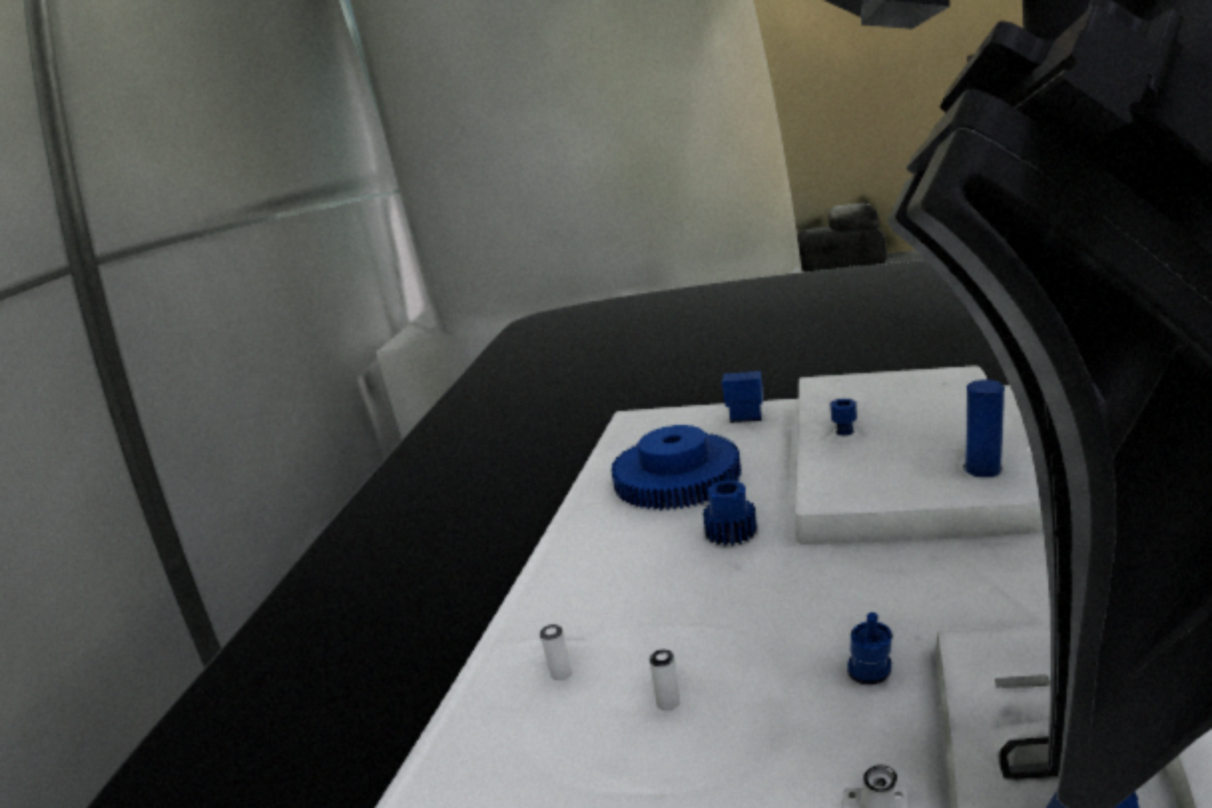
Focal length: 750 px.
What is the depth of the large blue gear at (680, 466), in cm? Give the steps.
Actual span ≈ 6.0 cm
Opposite edges: (612, 476), (739, 458)
Apparent span = sqrt((739 - 612)^2 + (476 - 458)^2) = 128 px
Distance from the camera = focal length * actual span / apparent span = 750 * 6.0 / 128 = 35.2 cm
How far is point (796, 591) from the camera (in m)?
0.25
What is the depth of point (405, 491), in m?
0.43
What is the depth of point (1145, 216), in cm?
6.3
